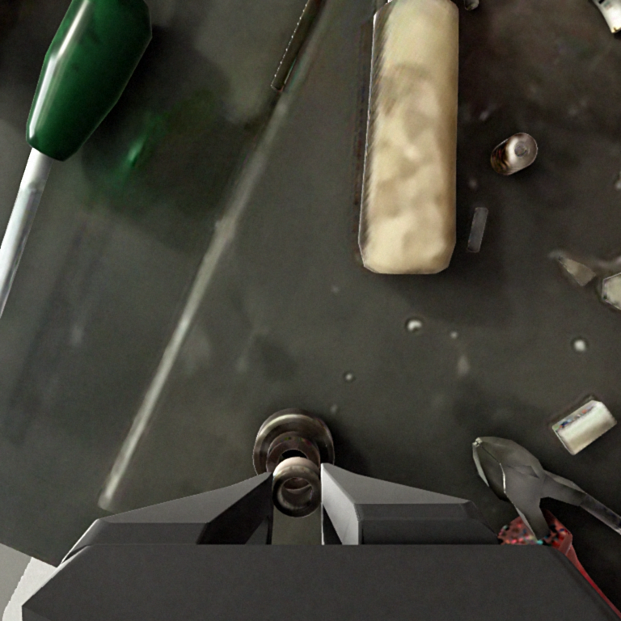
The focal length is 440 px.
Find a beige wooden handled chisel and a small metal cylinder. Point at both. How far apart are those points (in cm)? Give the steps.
Beige wooden handled chisel: pixel (420, 173), depth ≈ 13.1 cm
Small metal cylinder: pixel (523, 149), depth ≈ 14.9 cm
Difference in the image plane ≈ 4.2 cm
Depth difference = 14.9 − 13.1 = 1.8 cm
Total distance = √(difference in the image plane² + depth difference²) = √(4.2² + 1.8²) = 4.6 cm
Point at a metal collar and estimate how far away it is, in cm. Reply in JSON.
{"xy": [311, 472], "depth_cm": 13.1}
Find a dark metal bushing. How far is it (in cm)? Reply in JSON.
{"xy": [290, 442], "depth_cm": 15.1}
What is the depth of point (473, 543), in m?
0.061
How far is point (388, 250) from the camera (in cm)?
13.6
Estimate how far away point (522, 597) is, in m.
0.051
